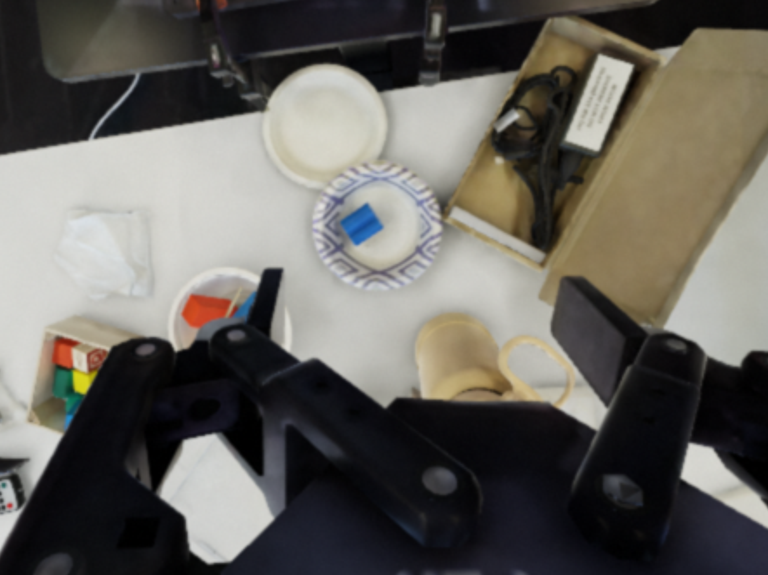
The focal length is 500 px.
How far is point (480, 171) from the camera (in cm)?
59.9
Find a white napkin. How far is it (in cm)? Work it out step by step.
Position in the image: (119, 242)
Edge pixels: (54, 255), (151, 252)
Apparent size = √((151 - 54)² + (255 - 252)²) = 97 px
Physical size ≈ 13.7 cm
Depth = focal length · physical size / apparent size = 500 · 13.7 / 97 = 70.6 cm
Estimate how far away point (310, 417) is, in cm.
8.2
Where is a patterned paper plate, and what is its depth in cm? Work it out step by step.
Position in the image: (421, 209)
Edge pixels: (331, 180), (423, 272)
Apparent size = √((423 - 331)² + (272 - 180)²) = 130 px
Physical size ≈ 15.1 cm
Depth = focal length · physical size / apparent size = 500 · 15.1 / 130 = 58.1 cm
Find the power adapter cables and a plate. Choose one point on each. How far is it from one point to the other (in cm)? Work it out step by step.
Power adapter cables: pixel (603, 79), depth ≈ 54.6 cm
Plate: pixel (337, 99), depth ≈ 61.7 cm
Offset in the image plane ≈ 28.9 cm
Depth offset = 61.7 - 54.6 = 7.1 cm
Distance = √(offset in the image plane² + depth offset²) = √(28.9² + 7.1²) = 29.8 cm
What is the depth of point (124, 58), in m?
0.51
